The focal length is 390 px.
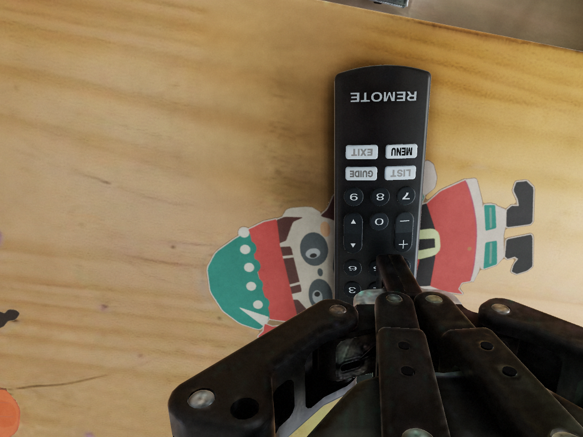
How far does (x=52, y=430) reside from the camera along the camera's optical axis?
22.2cm

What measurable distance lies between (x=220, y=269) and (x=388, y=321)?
0.10 m

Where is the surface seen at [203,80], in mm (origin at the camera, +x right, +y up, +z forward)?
(-36, 57, 167)

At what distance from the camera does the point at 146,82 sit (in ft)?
0.55

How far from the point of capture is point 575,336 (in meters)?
0.10

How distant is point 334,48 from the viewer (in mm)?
163

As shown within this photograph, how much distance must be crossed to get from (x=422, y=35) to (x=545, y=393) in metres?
0.14

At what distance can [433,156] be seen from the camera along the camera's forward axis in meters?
0.18

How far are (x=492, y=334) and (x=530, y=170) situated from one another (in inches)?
4.60

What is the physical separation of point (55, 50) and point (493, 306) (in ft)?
0.61

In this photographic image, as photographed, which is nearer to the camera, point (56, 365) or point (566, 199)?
point (566, 199)

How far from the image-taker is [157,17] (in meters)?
0.16

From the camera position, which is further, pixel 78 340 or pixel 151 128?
pixel 78 340

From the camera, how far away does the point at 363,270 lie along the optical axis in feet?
0.58

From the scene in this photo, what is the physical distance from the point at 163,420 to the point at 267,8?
0.705 ft

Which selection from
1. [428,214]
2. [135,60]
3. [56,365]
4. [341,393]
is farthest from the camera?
[56,365]

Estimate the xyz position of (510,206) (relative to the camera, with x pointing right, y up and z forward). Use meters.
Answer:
(0.105, 0.006, 0.184)

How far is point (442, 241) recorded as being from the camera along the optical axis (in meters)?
0.19

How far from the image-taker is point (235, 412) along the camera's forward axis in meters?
0.08

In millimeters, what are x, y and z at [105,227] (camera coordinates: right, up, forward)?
(-86, -4, 186)

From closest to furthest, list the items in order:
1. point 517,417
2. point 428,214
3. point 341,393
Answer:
point 517,417 < point 341,393 < point 428,214

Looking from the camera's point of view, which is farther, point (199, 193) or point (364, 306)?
point (199, 193)
